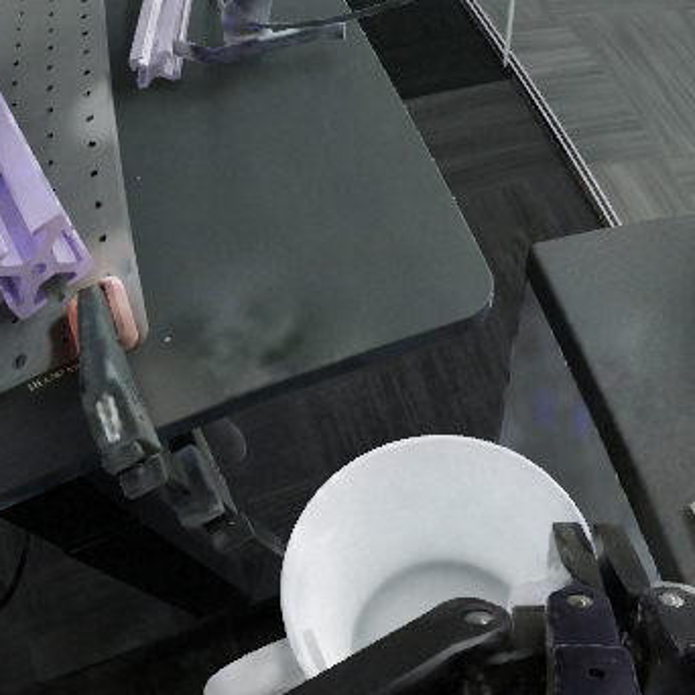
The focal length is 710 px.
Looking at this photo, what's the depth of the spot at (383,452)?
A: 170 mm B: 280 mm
A
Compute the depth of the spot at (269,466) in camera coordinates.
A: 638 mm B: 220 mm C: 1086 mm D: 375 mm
C
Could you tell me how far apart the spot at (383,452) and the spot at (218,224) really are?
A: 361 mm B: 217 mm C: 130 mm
B
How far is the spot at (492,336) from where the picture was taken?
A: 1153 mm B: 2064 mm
A
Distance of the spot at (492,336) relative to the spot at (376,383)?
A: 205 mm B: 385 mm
A
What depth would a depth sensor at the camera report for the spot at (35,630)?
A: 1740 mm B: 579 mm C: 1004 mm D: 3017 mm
C
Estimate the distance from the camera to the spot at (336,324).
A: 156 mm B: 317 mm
B
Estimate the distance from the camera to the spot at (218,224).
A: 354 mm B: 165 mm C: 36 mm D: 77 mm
A
